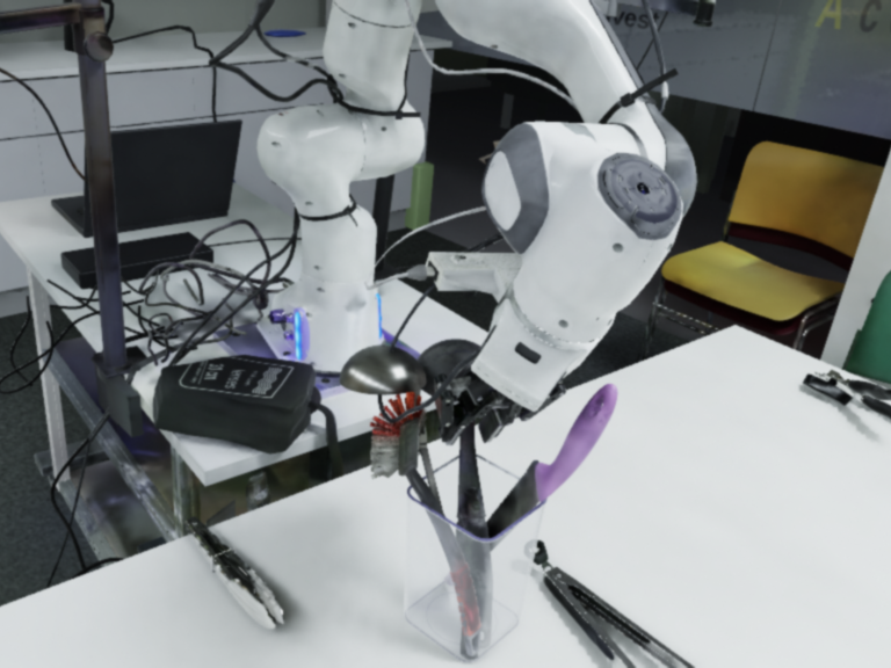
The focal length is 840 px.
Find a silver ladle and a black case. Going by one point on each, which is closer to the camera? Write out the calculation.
Silver ladle: at (375, 371), depth ≈ 82.5 cm
Black case: at (193, 397), depth ≈ 112.0 cm
Depths: 82.5 < 112.0
Answer: silver ladle
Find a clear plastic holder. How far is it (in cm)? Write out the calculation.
Pixel: (449, 592)
Edge pixels: (406, 546), (530, 574)
Size in pixels = √((530 − 406)² + (574 − 546)²) = 127 px
Real size ≈ 12.8 cm
Distance from the camera = focal length × real size ÷ size in pixels = 840 × 12.8 ÷ 127 = 84.7 cm
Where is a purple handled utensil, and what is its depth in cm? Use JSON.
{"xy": [582, 441], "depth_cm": 75.3}
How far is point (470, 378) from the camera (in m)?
0.774
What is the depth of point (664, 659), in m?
0.838
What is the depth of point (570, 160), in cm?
63.4
